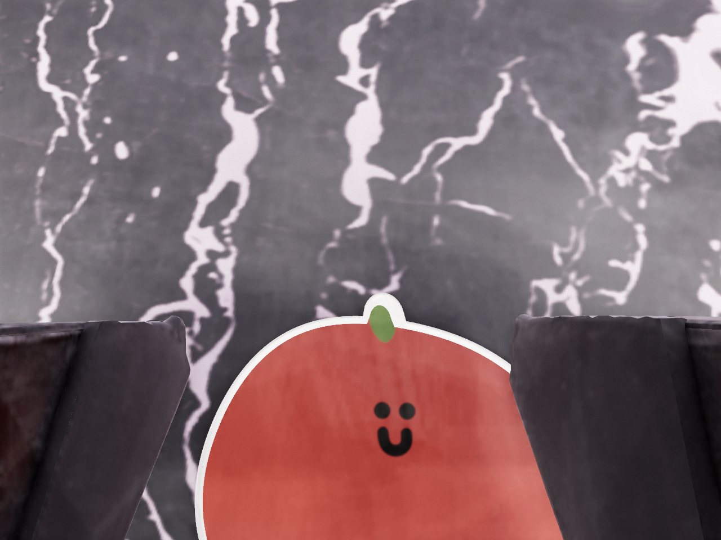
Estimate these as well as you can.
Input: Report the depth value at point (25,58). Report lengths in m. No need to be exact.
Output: 0.14 metres
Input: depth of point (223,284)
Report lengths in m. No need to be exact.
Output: 0.13 metres
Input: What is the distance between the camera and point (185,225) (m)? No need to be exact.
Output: 0.13 metres
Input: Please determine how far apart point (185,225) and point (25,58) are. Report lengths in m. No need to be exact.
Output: 0.07 metres
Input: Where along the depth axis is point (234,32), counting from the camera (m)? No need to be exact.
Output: 0.14 metres
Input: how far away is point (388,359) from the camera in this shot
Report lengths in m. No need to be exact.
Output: 0.12 metres
